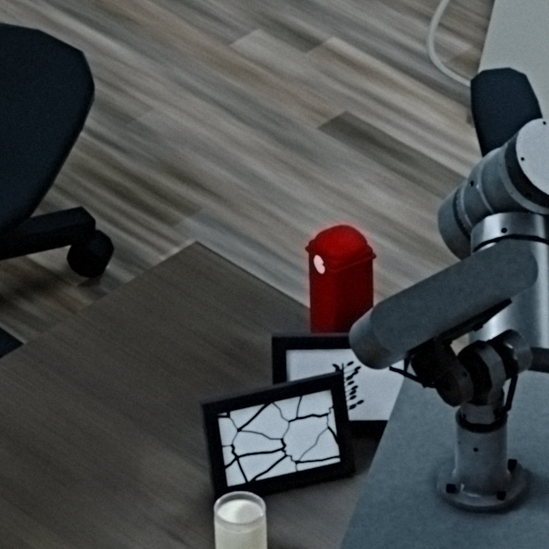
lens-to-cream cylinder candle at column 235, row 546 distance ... 4.28 m
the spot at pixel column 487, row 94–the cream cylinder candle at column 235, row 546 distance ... 1.06 m
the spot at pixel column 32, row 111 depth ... 5.60 m
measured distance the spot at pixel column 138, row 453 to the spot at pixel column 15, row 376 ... 0.19 m
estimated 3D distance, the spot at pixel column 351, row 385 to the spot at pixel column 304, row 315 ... 0.20 m
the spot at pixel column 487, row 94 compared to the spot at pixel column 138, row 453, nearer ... the spot at pixel column 138, row 453
